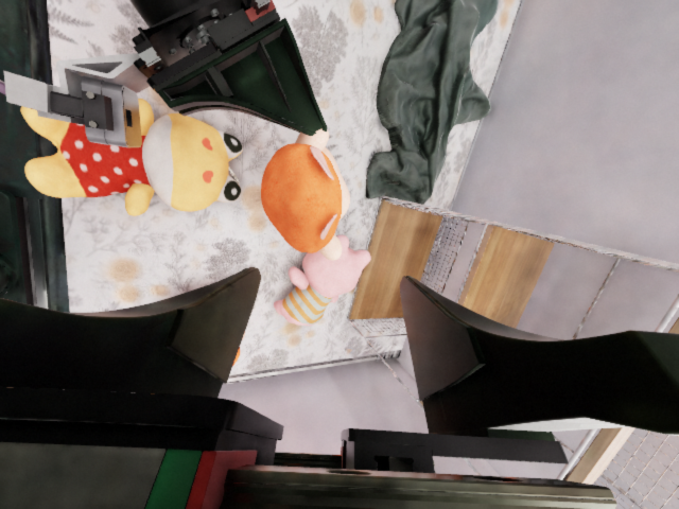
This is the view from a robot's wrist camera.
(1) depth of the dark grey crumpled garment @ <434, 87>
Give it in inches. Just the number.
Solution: 17.9
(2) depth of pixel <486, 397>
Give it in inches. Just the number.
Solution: 2.8
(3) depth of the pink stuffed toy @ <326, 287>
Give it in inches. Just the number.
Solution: 17.5
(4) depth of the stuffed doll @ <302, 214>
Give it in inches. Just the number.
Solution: 7.5
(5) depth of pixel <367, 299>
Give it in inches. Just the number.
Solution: 23.0
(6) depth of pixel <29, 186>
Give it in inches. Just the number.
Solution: 11.6
